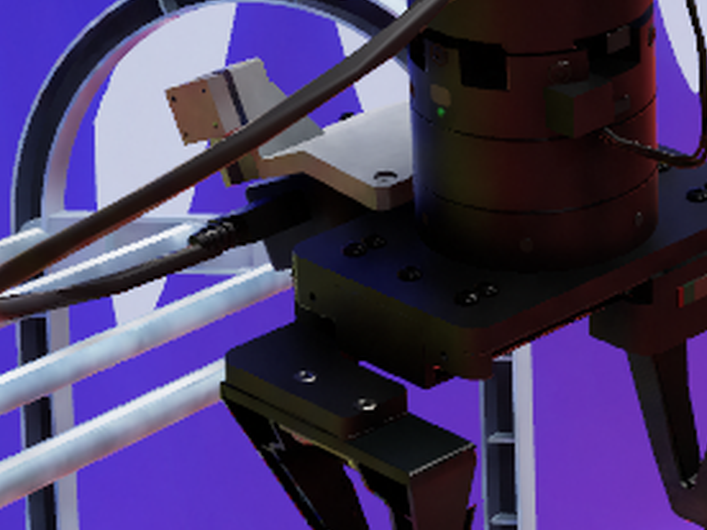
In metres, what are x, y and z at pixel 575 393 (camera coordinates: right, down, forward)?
(0.144, 0.083, 2.584)

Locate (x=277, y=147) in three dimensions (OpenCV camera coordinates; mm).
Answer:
(-19, -29, 978)

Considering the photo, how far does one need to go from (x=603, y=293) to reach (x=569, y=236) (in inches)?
0.60

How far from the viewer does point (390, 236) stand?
931 mm

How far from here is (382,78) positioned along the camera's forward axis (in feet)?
7.396

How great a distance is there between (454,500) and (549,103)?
92 millimetres

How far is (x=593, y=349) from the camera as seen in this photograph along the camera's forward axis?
8.583 feet

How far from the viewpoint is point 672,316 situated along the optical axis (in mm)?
925

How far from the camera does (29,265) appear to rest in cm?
82.7

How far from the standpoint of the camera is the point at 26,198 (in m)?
1.644

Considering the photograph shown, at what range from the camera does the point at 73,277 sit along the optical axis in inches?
59.09

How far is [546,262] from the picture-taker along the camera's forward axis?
35.76 inches

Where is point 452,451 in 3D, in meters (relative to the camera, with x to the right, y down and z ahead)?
(0.022, 0.042, 0.890)

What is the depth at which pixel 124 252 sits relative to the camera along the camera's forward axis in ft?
5.073
